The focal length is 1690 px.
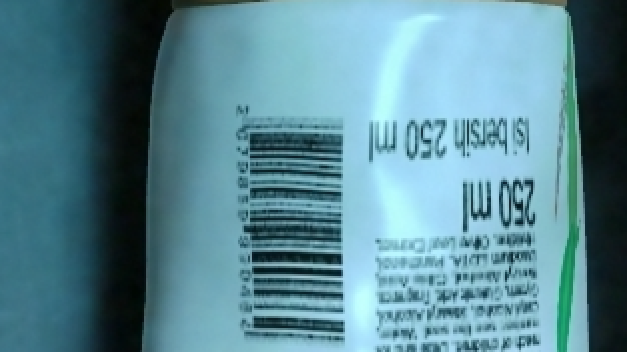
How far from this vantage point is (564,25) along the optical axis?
0.641 feet

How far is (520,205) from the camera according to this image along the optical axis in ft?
0.617

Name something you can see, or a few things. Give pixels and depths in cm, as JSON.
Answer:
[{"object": "white tube", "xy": [436, 311], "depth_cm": 18.4}]

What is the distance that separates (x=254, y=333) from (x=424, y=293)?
0.019 meters

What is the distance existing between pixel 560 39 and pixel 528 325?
3.3cm

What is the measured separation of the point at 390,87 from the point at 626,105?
0.063 meters

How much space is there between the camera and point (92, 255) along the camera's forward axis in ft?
0.726

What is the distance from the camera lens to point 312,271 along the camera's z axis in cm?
18.2

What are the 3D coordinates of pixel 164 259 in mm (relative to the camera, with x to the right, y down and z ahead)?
(-17, 10, 196)

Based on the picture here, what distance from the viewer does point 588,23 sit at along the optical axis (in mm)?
236

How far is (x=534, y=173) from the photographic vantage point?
19.0 cm

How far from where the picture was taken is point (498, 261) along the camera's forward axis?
0.186 m

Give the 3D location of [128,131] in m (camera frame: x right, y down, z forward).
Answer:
(-0.025, -0.006, 0.224)

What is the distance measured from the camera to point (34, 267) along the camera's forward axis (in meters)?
0.219

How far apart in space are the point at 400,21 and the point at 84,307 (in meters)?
0.066
